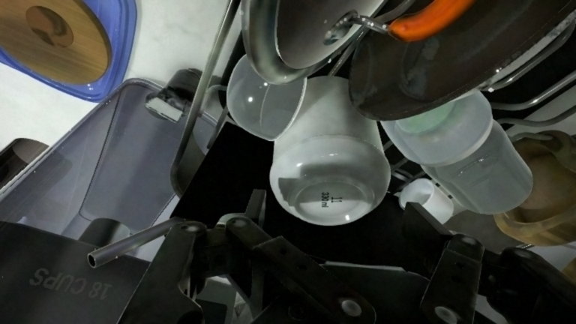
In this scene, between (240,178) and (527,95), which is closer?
(240,178)

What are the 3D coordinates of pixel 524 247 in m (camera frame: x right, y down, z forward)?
(0.222, 0.081, 0.240)

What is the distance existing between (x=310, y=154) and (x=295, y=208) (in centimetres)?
4.3

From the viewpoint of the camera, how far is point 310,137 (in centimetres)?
15.3

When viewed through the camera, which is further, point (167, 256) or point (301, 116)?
point (301, 116)

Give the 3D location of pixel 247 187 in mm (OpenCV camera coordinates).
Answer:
(-31, 20, 198)

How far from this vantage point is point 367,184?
15.4 centimetres

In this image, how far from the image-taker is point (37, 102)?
0.303 metres

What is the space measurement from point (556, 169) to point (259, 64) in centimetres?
26.4

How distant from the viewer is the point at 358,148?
149 millimetres

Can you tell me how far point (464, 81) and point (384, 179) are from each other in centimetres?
6.6

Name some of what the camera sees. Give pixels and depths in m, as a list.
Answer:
- steel straw (124, 247): 0.128 m

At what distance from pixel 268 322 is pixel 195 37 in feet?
0.825

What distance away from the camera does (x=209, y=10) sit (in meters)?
0.226

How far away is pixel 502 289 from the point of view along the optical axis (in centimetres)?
10.8

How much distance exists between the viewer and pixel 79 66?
0.831 ft

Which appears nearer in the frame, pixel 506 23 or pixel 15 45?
pixel 506 23

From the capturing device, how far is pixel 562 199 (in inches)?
7.84
